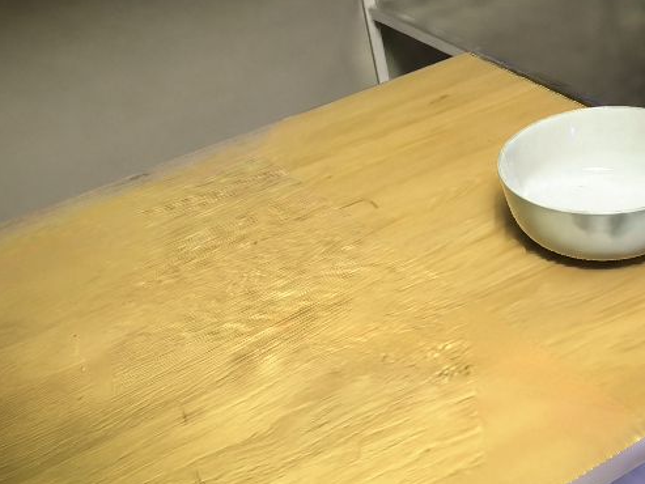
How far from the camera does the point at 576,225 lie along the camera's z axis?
0.526 meters

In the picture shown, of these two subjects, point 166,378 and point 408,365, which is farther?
point 166,378

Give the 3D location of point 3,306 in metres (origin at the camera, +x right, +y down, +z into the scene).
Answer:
(-0.311, 0.063, 0.731)

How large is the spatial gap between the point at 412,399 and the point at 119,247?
0.402m

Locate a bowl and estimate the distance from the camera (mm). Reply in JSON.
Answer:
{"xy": [561, 200], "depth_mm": 638}

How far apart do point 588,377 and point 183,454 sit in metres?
0.289

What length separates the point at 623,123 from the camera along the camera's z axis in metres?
0.635

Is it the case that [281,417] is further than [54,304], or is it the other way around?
[54,304]

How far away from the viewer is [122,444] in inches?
21.19

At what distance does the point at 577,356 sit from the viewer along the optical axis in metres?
0.496

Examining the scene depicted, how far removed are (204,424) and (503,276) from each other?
0.265 meters

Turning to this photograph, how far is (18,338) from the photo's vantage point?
0.680 meters

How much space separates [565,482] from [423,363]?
0.465ft

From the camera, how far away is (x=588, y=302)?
0.537 meters

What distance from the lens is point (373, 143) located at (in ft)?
2.753

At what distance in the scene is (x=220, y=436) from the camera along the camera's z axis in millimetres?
520

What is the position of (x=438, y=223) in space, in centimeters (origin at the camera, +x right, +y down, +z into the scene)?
(11.2, -1.8, 67.3)

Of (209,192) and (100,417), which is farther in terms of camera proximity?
(209,192)
